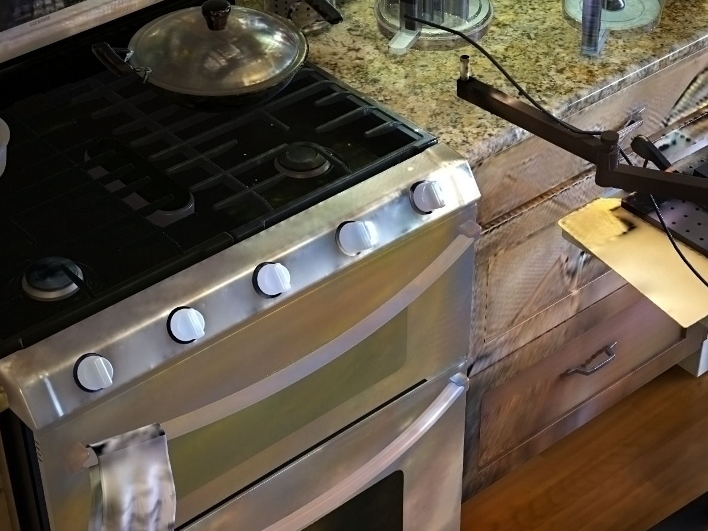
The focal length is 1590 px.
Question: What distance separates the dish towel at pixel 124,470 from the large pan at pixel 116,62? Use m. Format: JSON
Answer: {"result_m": 0.63}

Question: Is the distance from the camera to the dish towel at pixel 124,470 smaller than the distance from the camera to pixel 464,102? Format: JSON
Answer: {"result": true}

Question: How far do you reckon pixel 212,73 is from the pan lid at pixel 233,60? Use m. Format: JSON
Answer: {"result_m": 0.04}

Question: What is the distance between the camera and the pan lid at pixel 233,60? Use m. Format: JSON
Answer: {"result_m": 2.35}

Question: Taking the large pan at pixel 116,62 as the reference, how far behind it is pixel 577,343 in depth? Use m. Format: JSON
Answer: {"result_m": 0.59}

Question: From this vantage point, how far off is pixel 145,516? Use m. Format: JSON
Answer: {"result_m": 2.06}

